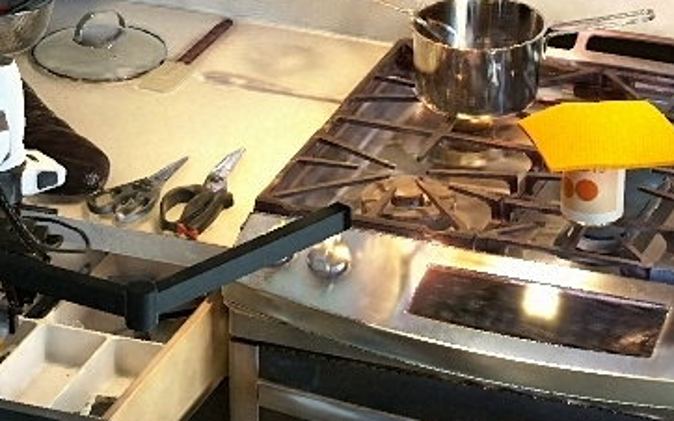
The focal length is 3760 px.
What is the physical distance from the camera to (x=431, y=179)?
4.582 metres

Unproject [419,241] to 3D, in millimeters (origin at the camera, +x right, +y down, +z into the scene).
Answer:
(97, 36, 4378)

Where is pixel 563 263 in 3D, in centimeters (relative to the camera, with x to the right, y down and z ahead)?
(26.9, 6.3, 446.9)

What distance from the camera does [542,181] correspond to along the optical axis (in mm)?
4569

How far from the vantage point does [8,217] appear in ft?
13.549

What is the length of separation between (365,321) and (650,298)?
326mm

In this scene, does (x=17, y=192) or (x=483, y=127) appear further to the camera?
(x=483, y=127)

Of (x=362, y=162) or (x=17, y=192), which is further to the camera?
(x=362, y=162)

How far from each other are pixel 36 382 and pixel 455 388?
50.3 centimetres

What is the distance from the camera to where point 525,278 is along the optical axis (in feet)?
14.160

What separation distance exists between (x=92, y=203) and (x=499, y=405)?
56.3 centimetres

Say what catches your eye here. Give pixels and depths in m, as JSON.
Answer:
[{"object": "steel pot", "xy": [490, 73], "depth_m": 4.613}, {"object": "yellow square sheet", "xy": [578, 140], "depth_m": 4.341}]

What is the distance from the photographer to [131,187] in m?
4.557

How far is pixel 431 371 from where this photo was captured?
4354 millimetres

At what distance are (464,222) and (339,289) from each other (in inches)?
10.80

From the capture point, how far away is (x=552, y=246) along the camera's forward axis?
4.347 metres

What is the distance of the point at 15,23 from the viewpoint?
487.5 centimetres
